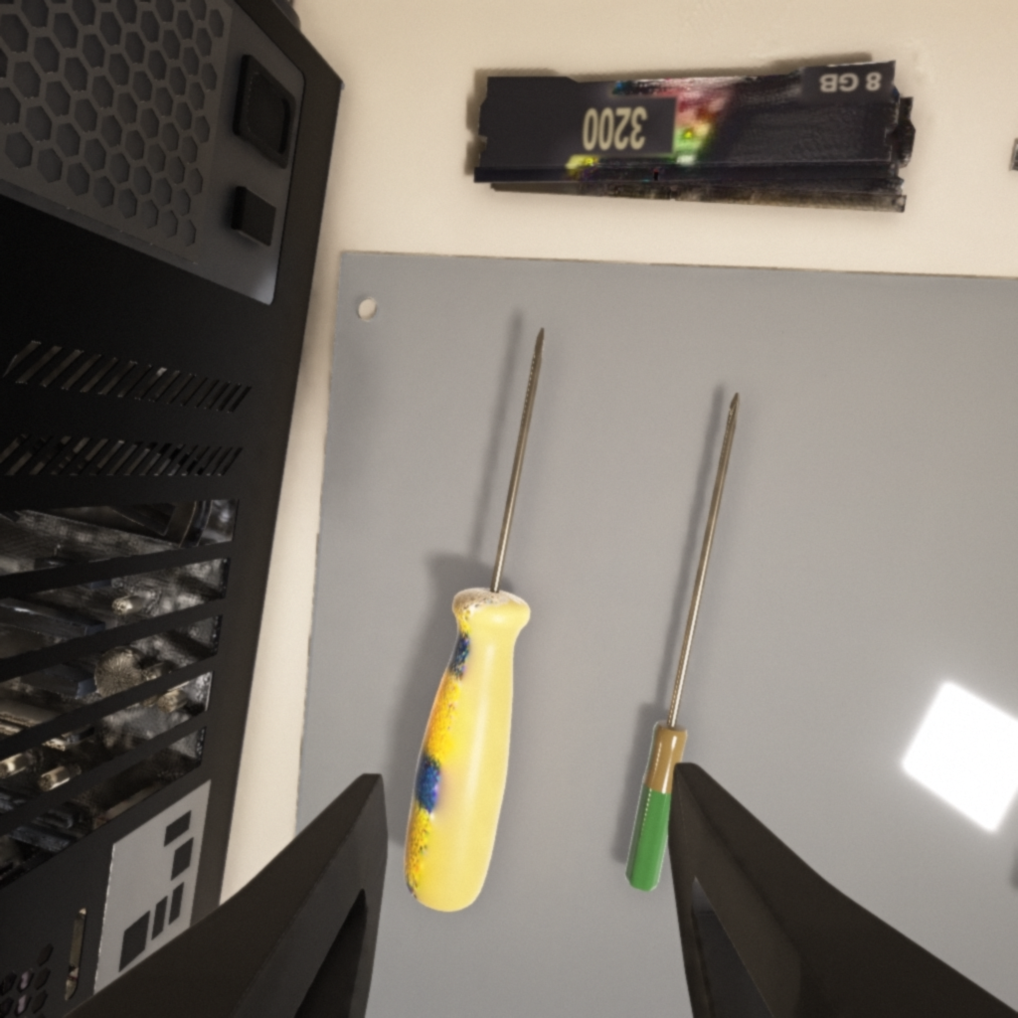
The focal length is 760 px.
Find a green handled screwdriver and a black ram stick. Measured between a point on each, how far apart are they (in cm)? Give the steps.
Green handled screwdriver: at (655, 794), depth: about 25.4 cm
Black ram stick: at (635, 116), depth: about 24.6 cm
Gap across the image: about 22.2 cm
Depth gap = 25.4 - 24.6 = 0.8 cm
Distance = sqrt(gap across the image^2 + depth gap^2) = sqrt(22.2^2 + 0.8^2) = 22.2 cm
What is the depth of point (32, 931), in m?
0.20
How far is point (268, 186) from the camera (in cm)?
24.6
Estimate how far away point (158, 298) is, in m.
0.20
